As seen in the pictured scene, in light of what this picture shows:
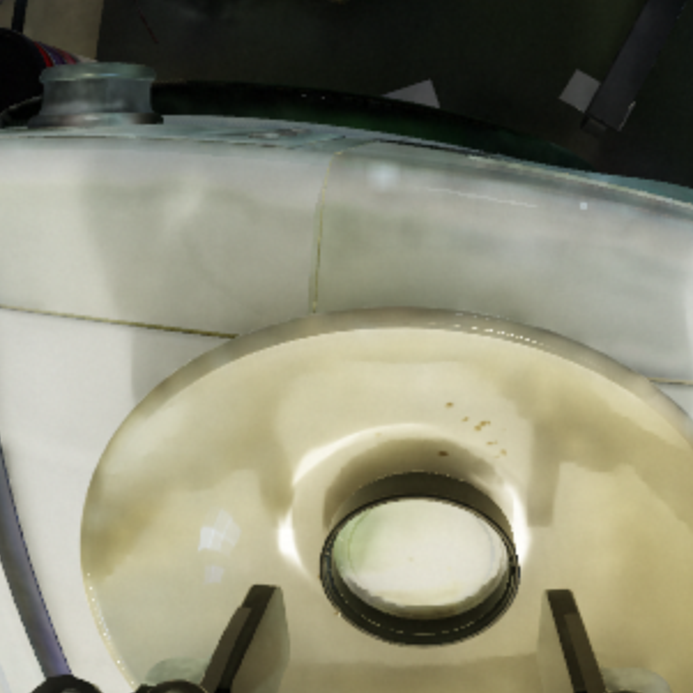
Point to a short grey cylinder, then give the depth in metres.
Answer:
(63,90), 0.194 metres

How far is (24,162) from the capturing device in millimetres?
144

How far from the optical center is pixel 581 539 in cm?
13.7

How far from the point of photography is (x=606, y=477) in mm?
127

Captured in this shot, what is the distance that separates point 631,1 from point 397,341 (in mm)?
1212

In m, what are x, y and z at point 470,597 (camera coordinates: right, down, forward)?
(0.032, 0.069, 0.147)

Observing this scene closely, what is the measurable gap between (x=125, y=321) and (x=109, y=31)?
1296mm

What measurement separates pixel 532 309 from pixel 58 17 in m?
1.47

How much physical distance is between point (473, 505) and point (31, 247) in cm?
13.6

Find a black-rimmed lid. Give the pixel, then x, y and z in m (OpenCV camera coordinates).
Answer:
(399, 588), at (0.013, 0.066, 0.149)

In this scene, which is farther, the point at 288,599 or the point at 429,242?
the point at 288,599

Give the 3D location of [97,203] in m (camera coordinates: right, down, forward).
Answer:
(-0.066, -0.036, 0.142)

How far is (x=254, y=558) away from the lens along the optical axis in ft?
0.50

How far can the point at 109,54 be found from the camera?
1139mm

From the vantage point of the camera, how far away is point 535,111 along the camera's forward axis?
1.03 m

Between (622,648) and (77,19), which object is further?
(77,19)

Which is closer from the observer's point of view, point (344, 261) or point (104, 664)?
point (344, 261)

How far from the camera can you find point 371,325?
8.9 cm

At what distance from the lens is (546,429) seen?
12.9 centimetres
